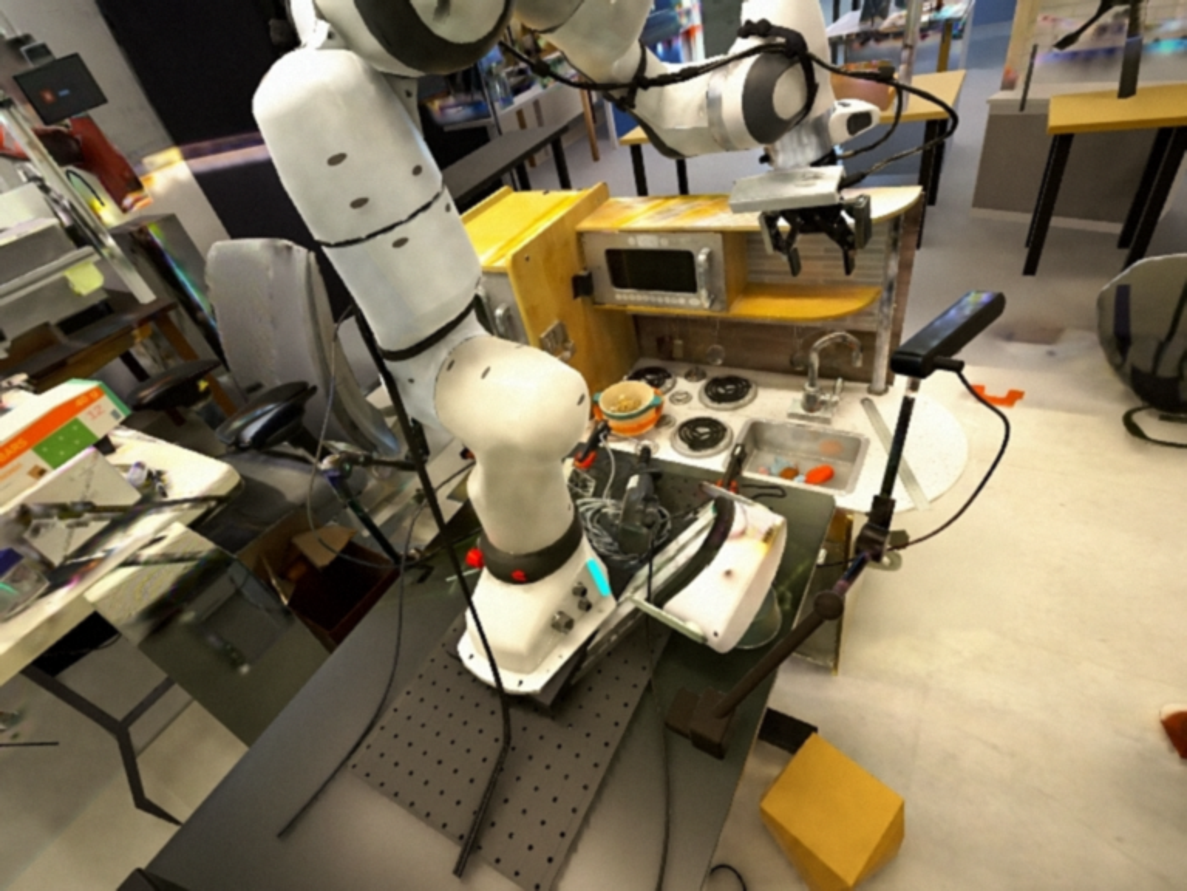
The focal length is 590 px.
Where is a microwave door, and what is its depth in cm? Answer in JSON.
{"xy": [694, 273], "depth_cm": 117.8}
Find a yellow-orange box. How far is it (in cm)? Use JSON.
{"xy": [858, 831], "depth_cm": 101.9}
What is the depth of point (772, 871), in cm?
114.7
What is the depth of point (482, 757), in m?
0.703
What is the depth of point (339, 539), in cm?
131.8
